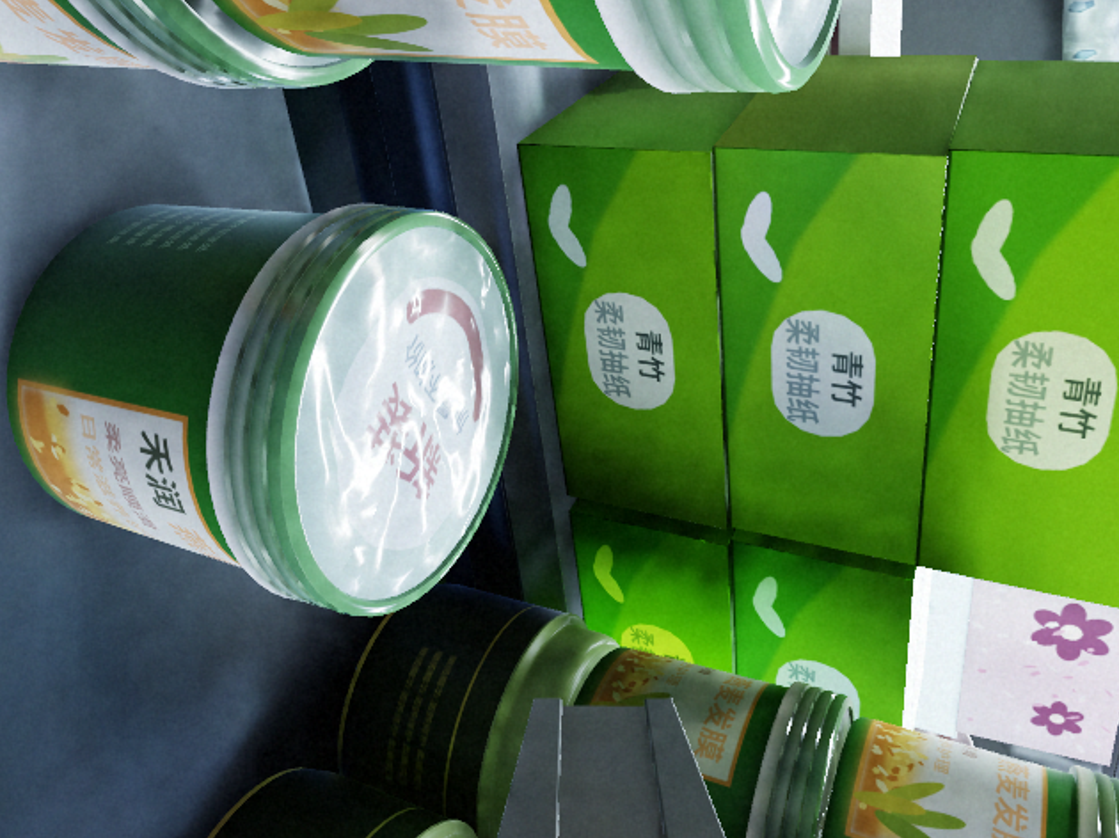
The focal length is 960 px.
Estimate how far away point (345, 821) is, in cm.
30.9
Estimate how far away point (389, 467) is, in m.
0.22
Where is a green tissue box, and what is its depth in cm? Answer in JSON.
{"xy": [867, 286], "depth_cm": 35.8}
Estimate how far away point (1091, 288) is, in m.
0.33
